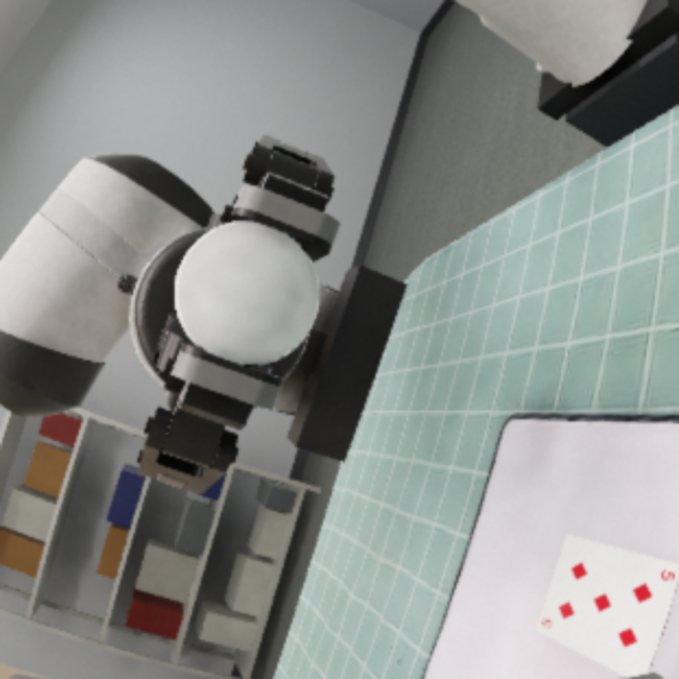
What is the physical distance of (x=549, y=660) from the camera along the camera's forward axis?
0.267 meters

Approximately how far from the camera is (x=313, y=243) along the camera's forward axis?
0.117 m

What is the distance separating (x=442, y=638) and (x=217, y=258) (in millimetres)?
351

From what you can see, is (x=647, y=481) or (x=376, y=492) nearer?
(x=647, y=481)

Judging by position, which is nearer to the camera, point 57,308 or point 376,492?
point 57,308

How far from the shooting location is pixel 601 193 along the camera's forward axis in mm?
384

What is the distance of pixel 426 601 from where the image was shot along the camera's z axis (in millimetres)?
414

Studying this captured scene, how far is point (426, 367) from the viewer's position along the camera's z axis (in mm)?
578

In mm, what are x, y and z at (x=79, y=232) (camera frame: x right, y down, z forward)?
(-149, -62, 312)

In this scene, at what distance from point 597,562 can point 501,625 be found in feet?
0.279

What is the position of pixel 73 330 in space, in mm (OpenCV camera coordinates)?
(-155, -5, 318)

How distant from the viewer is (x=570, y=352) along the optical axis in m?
0.364

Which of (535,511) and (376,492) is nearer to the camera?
(535,511)

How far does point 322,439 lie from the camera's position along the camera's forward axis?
0.890ft

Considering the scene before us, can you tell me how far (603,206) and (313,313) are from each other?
0.333 metres

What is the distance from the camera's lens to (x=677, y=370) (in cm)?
26.8

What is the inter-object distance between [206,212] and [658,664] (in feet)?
1.134
